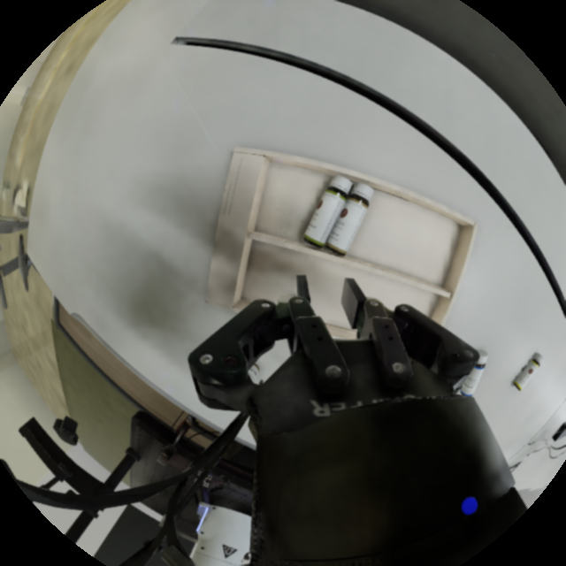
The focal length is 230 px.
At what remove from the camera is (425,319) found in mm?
111

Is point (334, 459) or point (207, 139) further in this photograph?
point (207, 139)

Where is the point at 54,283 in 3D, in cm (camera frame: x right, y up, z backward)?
(-56.1, -0.1, -36.5)

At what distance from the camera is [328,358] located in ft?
0.260

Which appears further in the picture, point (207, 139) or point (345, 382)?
point (207, 139)

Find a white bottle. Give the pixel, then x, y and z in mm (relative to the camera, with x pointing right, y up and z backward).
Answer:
[343, 239], at (61, 44, -223)

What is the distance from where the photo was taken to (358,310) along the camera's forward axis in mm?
137

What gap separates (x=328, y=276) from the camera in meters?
0.260

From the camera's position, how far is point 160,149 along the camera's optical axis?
251 millimetres

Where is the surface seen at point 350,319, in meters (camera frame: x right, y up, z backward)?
(0.045, -0.025, -0.148)

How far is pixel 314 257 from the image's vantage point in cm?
25.7

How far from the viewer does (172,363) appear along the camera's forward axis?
0.339 m

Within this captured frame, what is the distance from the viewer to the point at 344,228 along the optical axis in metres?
0.220

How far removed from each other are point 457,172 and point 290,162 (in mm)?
207

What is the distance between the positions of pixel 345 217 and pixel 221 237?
133 mm

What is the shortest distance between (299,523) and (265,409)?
0.041 m

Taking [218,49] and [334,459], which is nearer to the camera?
[334,459]

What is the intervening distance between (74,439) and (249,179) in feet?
0.798
